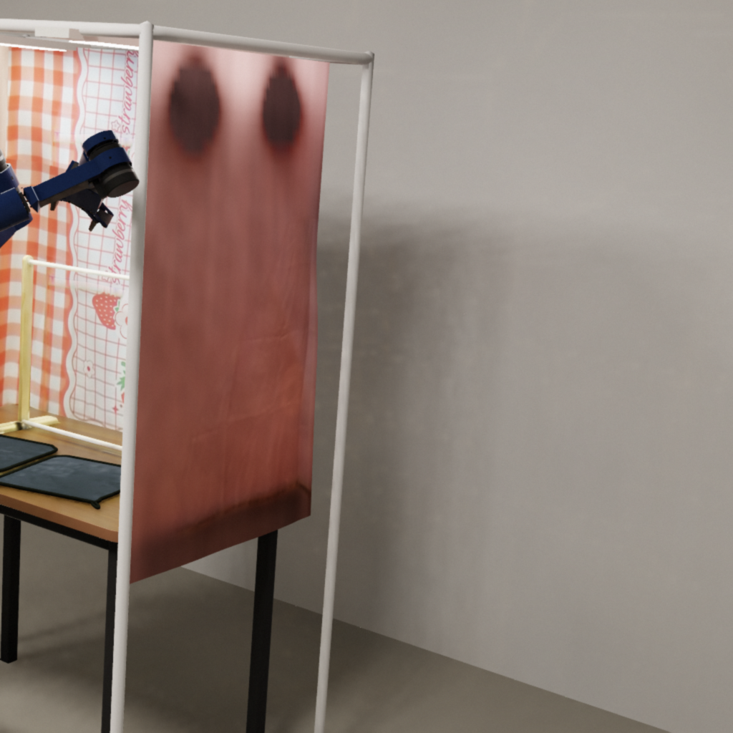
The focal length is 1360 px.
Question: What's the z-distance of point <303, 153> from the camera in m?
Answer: 3.08

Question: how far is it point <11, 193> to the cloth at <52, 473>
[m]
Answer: 0.98

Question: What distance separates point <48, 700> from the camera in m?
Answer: 3.66

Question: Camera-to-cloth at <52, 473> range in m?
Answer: 3.14

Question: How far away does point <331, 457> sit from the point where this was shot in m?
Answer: 4.32

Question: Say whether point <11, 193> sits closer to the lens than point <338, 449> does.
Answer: Yes

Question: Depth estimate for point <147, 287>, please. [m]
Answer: 2.68

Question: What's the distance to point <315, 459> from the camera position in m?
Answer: 4.36

